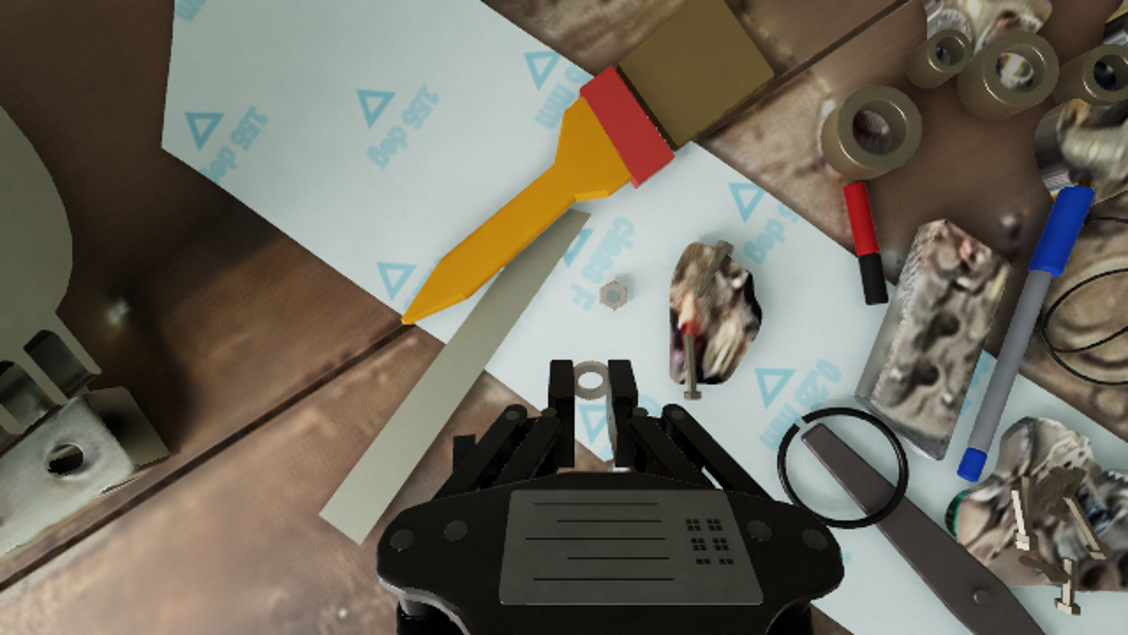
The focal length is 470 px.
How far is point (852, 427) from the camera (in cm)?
21.6
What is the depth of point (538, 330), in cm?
21.7
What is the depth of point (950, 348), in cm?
20.1
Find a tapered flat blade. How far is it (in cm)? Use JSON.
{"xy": [959, 581], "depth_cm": 20.9}
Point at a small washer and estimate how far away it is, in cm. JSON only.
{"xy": [589, 395], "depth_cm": 15.5}
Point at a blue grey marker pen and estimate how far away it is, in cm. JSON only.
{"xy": [1068, 203], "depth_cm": 20.6}
